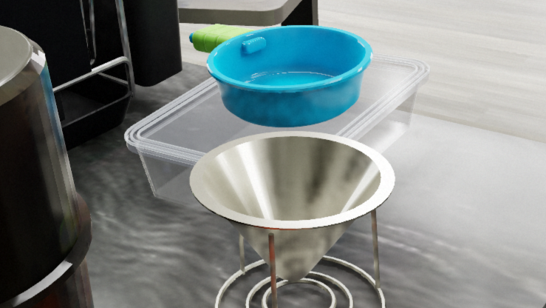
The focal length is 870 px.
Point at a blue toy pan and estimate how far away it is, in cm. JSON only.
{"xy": [323, 64], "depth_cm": 67.0}
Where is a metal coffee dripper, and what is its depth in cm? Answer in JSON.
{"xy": [286, 190], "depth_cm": 49.9}
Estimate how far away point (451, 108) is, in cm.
245.4
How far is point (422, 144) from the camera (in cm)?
65.7
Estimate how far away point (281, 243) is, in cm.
44.1
